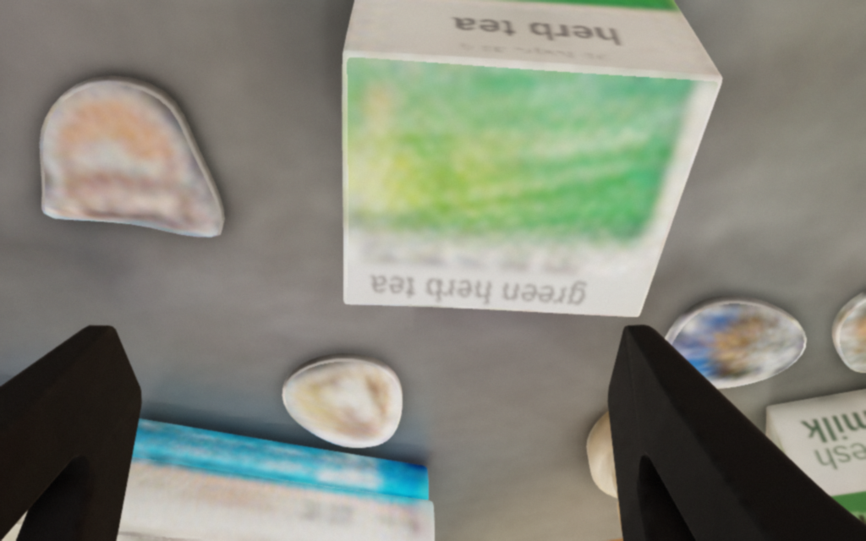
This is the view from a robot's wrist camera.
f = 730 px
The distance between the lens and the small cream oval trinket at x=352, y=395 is thirteen inches.
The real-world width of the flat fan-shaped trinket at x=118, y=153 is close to two inches.
